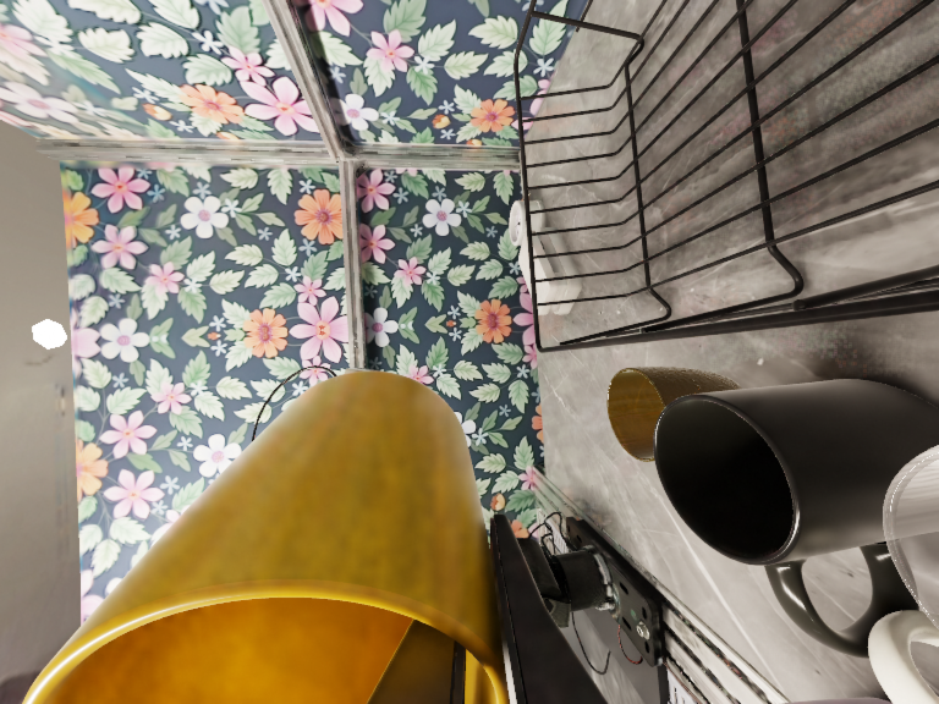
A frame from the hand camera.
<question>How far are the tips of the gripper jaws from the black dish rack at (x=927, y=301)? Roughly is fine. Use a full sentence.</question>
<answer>The distance separating the black dish rack at (x=927, y=301) from the fingertips is 13cm.</answer>
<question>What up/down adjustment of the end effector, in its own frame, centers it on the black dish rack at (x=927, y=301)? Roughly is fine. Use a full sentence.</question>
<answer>For the arm to point straight at the black dish rack at (x=927, y=301), its up/down shift in the gripper frame is 7cm up.</answer>
